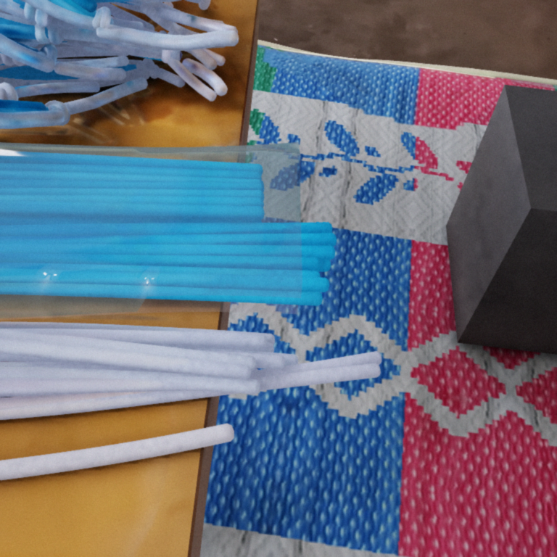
Does the blue pipe cleaner at [312, 281] lie beyond 60 cm of the camera?
A: Yes
B: No
Answer: B
How far does the blue pipe cleaner at [312, 281] sit from the spot at [434, 9]?
A: 127.5 cm
B: 37.8 cm
C: 69.4 cm
Answer: A
Any idea how far the spot at [37, 371] is from the long white stick at [66, 340]?
Answer: 1.5 cm
The spot at [37, 371] is how far from the camera?
A: 34.3 cm
B: 23.6 cm
C: 49.8 cm
Answer: B
